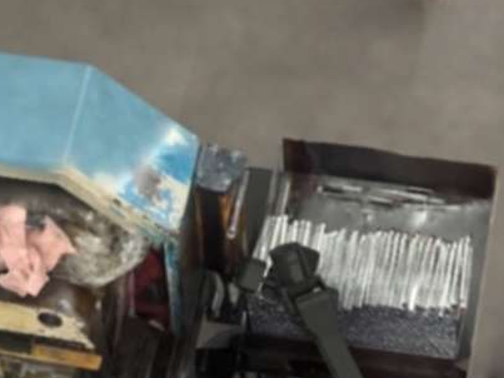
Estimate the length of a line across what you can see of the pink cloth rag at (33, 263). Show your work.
True size ~ 12.2 cm
Edge pixels: (33, 226), (33, 295)
Apparent size = 295 - 226 = 69 px
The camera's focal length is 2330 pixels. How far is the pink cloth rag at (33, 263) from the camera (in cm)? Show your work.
Depth = focal length * true size / apparent size = 2330 * 12.2 / 69 = 412.0 cm
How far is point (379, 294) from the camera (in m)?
4.252
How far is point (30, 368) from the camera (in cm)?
411.3
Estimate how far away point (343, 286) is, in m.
4.290
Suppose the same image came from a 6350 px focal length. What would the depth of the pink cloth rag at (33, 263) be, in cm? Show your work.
Depth = focal length * true size / apparent size = 6350 * 12.2 / 69 = 1122.8 cm
